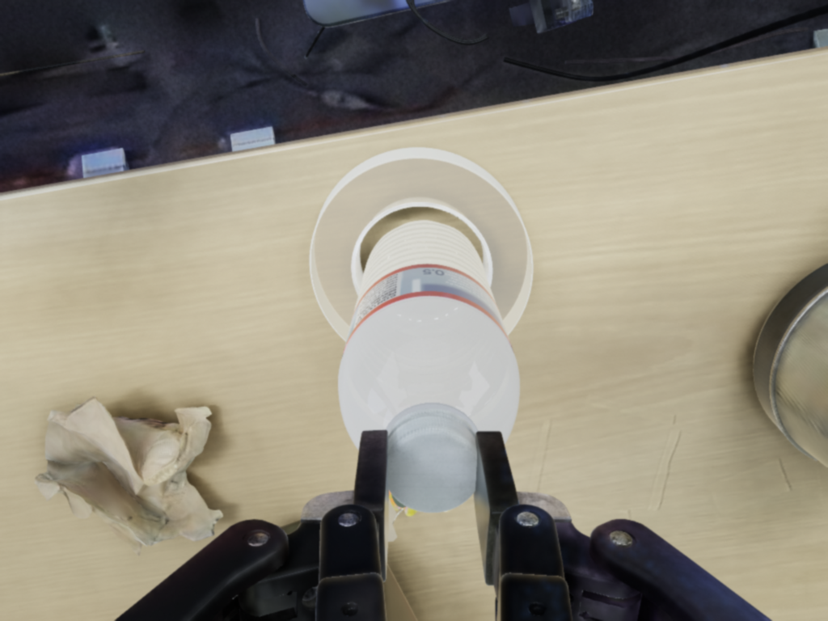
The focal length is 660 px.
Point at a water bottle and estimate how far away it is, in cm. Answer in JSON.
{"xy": [456, 361], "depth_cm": 20.1}
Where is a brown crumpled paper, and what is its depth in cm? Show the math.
Pixel: (145, 457)
Endpoints: (124, 542), (136, 419)
Span in pixels = sqrt((136 - 124)**2 + (542 - 419)**2) = 124 px
True span ~ 7.8 cm
Distance = focal length * true span / span in pixels = 660 * 7.8 / 124 = 41.5 cm
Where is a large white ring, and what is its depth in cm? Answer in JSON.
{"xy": [332, 270], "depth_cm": 37.9}
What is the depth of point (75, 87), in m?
1.16
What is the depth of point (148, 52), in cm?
113.7
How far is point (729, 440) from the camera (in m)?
0.45
